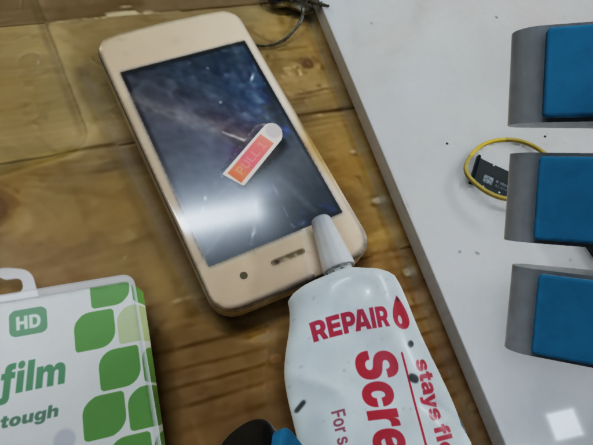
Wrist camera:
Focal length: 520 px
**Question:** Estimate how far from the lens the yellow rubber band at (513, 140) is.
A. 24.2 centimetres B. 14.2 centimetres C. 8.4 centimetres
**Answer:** A

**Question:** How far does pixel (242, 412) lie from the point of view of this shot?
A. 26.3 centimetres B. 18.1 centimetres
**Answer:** B

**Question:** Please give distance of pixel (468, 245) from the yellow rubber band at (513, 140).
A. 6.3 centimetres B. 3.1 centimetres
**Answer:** A

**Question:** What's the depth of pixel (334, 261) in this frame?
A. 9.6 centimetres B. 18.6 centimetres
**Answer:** B

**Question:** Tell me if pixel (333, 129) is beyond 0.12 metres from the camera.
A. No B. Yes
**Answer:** B

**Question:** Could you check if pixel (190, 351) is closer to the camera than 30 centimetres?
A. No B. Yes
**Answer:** B

